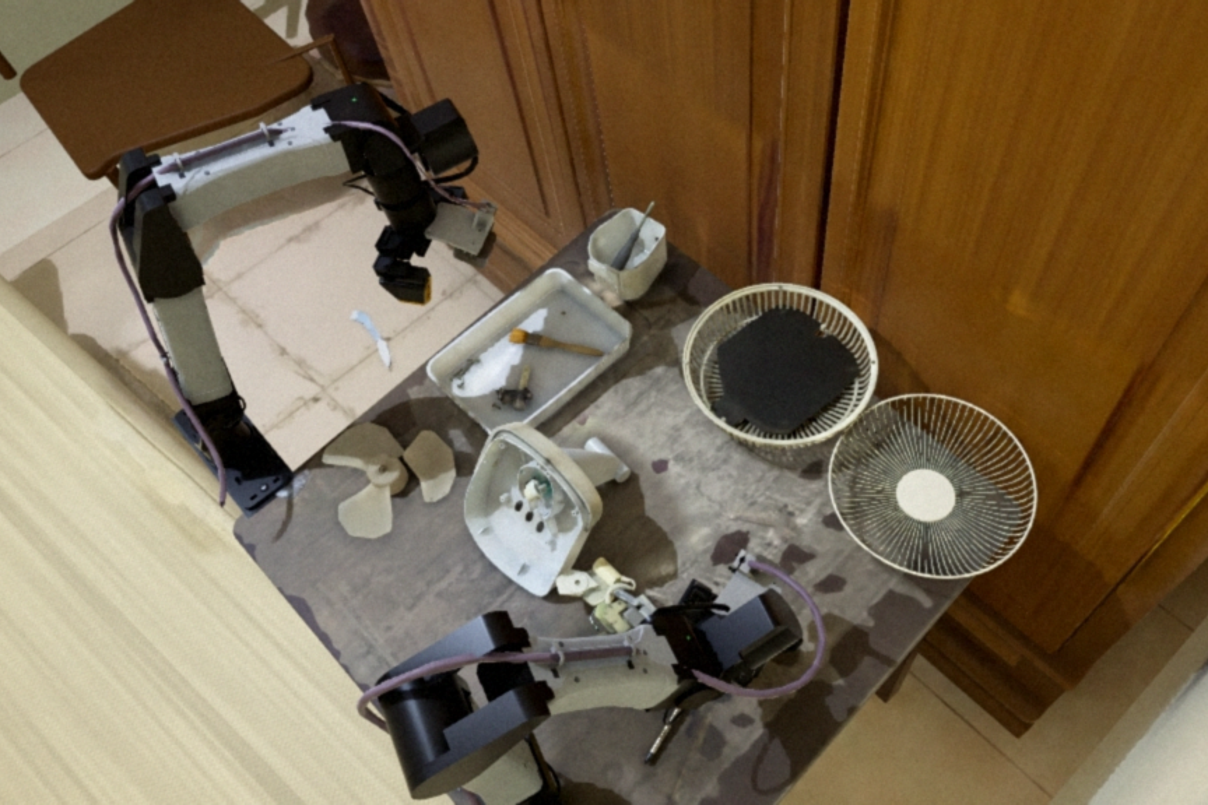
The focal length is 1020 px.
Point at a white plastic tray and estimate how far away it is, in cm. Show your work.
Position in the image: (547, 378)
Endpoints: (463, 409), (600, 299)
Apparent size = sqrt((600 - 463)^2 + (409 - 299)^2) = 176 px
True size: about 24.2 cm
Distance = focal length * true size / apparent size = 1020 * 24.2 / 176 = 140.2 cm
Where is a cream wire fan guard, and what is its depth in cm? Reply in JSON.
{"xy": [930, 502], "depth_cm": 125.8}
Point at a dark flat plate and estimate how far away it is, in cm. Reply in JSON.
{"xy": [796, 380], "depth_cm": 133.6}
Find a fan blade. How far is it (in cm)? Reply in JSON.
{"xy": [367, 447], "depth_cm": 133.6}
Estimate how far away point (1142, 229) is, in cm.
93.3
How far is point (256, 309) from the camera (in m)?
2.54
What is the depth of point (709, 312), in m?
1.36
